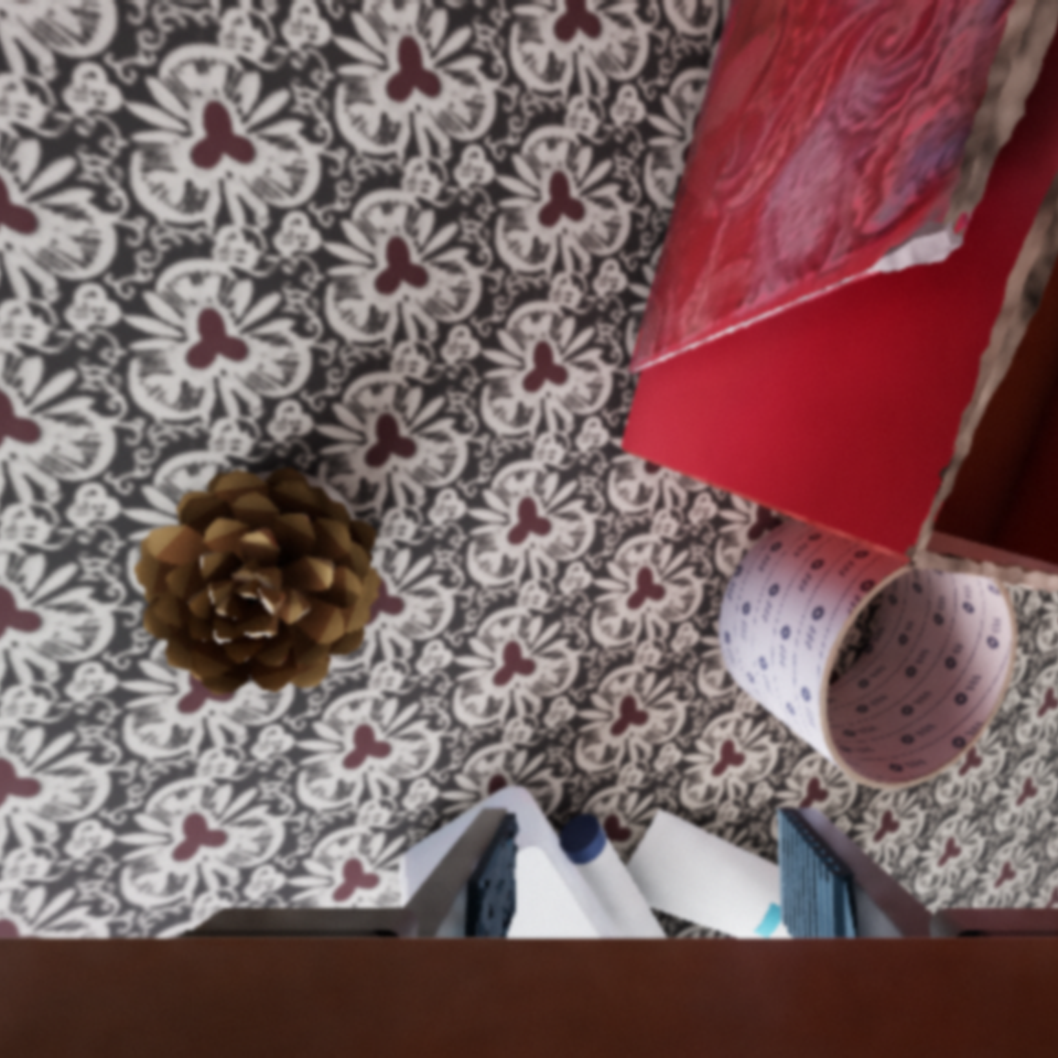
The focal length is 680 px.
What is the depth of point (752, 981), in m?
0.064
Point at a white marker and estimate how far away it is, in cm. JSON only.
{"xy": [600, 865], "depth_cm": 23.0}
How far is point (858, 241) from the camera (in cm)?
12.1
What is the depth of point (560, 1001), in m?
0.060
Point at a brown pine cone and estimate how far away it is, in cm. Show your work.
Pixel: (294, 594)
Edges: (253, 474), (262, 689)
Size in the image = √((262 − 253)² + (689 − 474)²) = 215 px
Real size ≈ 4.6 cm
Depth = focal length × real size / size in the image = 680 × 4.6 / 215 = 14.5 cm
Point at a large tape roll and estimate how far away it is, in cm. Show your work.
Pixel: (944, 708)
Edges: (719, 618), (1000, 704)
Size in the image = √((1000 − 719)² + (704 − 618)²) = 294 px
Real size ≈ 9.6 cm
Depth = focal length × real size / size in the image = 680 × 9.6 / 294 = 22.2 cm
